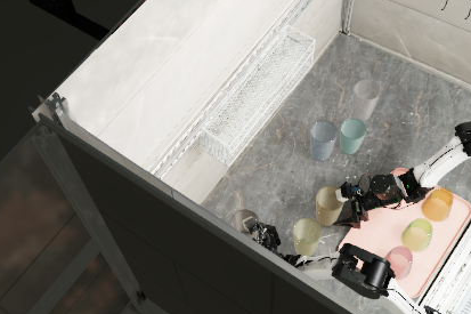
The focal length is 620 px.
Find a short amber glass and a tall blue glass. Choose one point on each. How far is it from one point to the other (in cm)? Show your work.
Short amber glass: at (436, 202), depth ≈ 184.4 cm
Tall blue glass: at (322, 129), depth ≈ 201.3 cm
Offset in the image plane ≈ 38.4 cm
Depth offset = 201.3 − 184.4 = 16.9 cm
Straight-line distance = √(offset in the image plane² + depth offset²) = √(38.4² + 16.9²) = 42.0 cm
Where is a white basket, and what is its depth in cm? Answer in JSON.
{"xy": [202, 141], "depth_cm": 175.1}
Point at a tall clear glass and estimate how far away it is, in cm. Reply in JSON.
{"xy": [364, 105], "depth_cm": 201.6}
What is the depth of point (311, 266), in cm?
161.3
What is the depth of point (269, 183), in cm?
205.3
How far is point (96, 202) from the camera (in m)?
1.36
